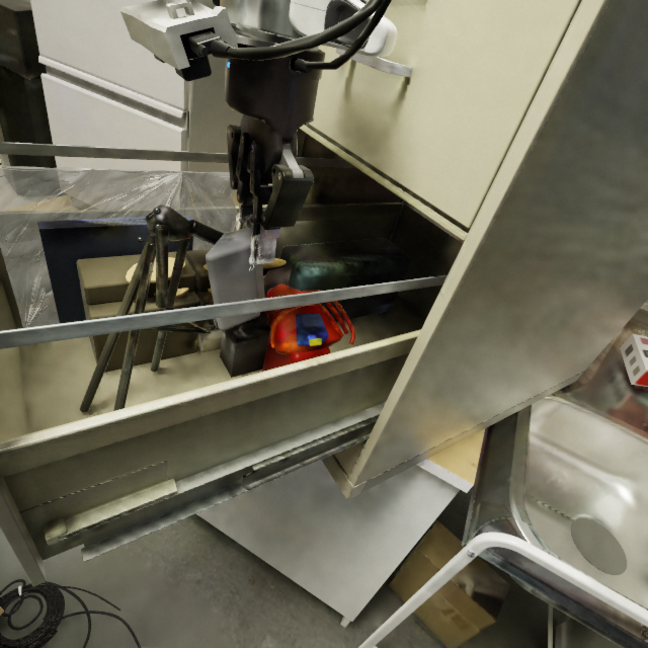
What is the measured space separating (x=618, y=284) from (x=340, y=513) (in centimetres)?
73.0

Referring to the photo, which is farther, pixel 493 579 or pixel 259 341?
pixel 493 579

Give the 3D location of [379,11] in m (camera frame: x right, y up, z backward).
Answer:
(0.028, 0.159, -0.205)

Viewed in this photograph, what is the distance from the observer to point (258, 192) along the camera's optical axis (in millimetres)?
350

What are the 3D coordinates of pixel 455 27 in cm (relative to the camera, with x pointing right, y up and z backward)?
(10.7, 24.2, -33.0)

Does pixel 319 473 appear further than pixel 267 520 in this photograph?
No

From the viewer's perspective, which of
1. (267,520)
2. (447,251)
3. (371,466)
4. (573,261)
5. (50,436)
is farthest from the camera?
(267,520)

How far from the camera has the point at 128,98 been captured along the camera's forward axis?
33.02 inches

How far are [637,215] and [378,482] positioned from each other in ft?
1.67

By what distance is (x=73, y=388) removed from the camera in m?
0.49

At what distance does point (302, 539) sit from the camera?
1.08 meters

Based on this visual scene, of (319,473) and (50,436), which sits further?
(319,473)

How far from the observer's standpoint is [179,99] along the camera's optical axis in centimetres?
78.2

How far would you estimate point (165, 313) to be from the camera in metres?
0.28

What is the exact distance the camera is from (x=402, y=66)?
0.36m

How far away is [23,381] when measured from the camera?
48.4 cm

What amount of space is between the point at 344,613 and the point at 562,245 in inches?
47.07

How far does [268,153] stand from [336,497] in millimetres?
800

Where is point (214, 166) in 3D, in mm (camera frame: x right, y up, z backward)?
(-261, 373, -955)

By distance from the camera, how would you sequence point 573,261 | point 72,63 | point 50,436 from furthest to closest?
point 72,63 → point 573,261 → point 50,436

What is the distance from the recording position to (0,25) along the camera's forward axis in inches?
43.17

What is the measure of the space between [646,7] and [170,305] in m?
0.48

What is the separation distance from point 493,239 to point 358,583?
1031 millimetres
